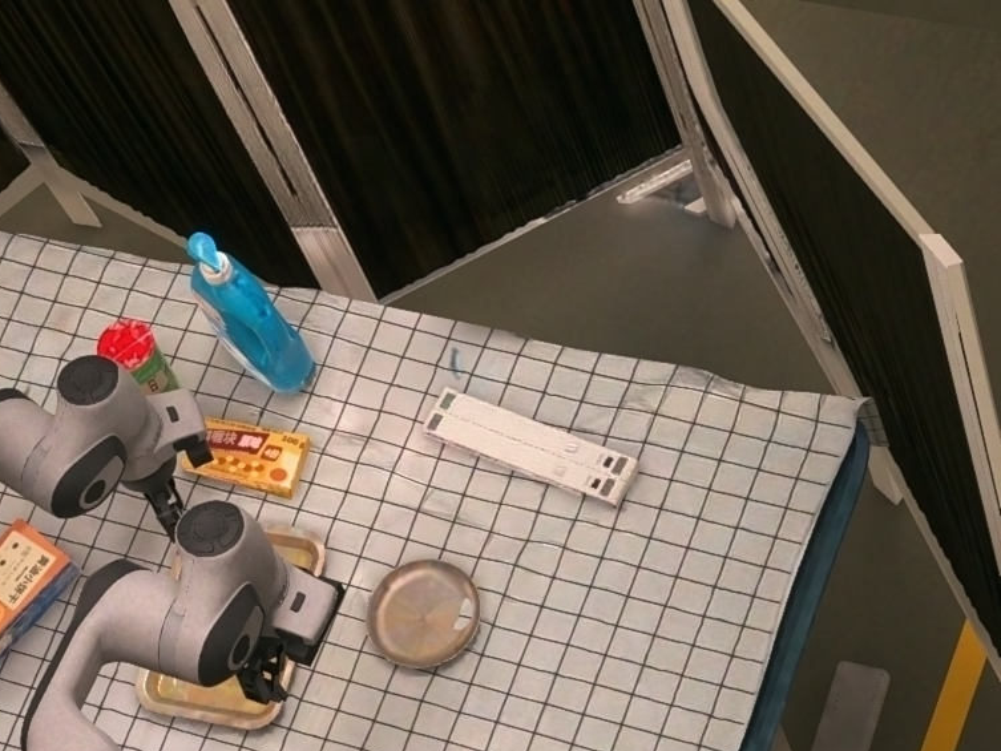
Is the long flat white slab at (536, 439)'s width under 0.04 meters? Write 1 for yes and 0 for no.
0
